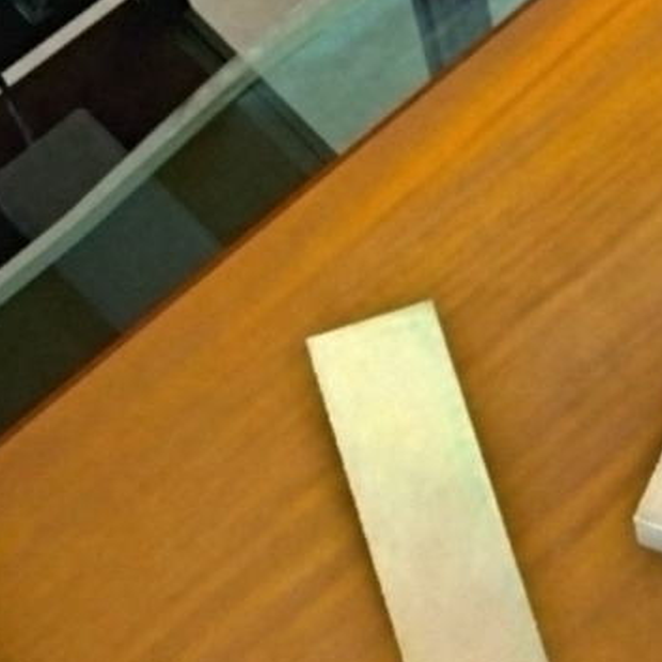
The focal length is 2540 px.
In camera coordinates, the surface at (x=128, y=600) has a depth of 58 cm.
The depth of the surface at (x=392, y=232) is 61 cm.
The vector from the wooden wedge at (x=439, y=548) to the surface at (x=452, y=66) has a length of 13 cm.
